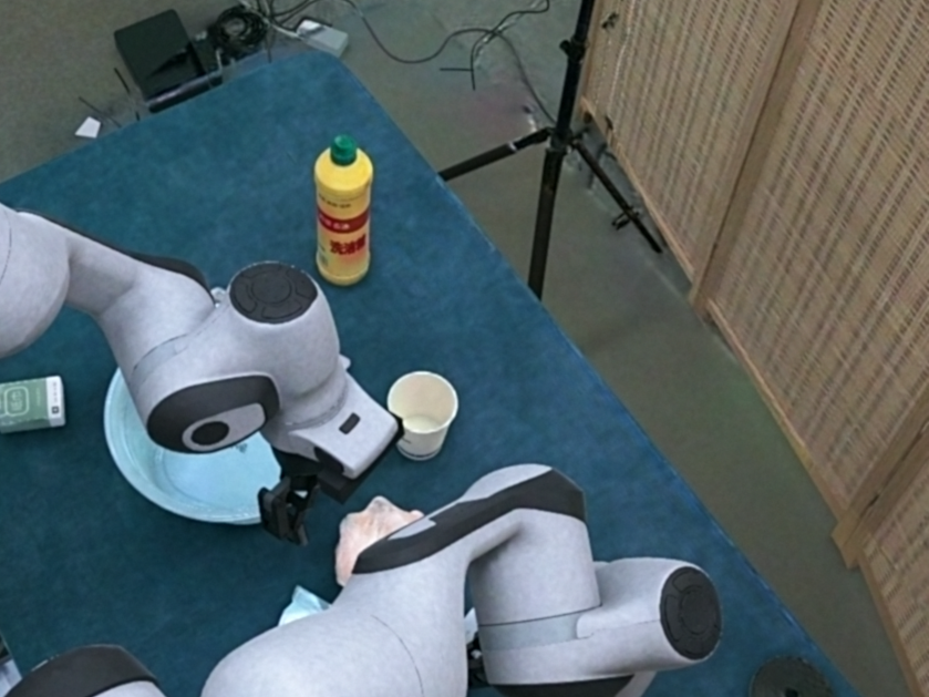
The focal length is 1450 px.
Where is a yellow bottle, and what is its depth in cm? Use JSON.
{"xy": [342, 254], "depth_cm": 167.2}
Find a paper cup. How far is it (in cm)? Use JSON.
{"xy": [423, 438], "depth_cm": 154.9}
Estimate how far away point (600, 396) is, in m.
1.654
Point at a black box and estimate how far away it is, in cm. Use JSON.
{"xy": [144, 49], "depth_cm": 289.0}
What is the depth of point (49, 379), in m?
1.629
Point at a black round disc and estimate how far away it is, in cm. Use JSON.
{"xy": [793, 674], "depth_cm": 146.5}
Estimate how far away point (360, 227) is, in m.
1.640
